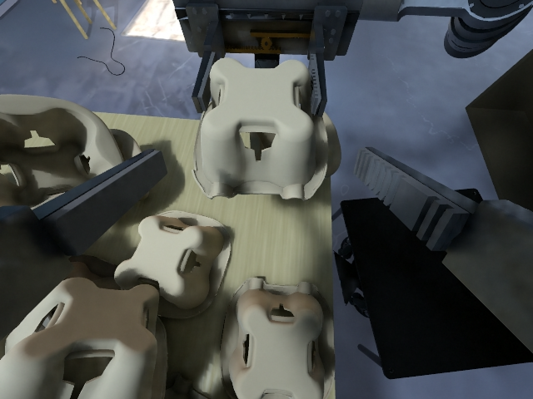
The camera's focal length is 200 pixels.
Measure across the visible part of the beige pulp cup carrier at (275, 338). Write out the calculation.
True size ≈ 11.0 cm
Endpoints: (221, 338), (333, 338)
Size in the image = 333 - 221 = 112 px
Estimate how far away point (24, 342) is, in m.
0.09
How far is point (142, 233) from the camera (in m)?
0.18
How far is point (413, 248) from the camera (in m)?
0.63
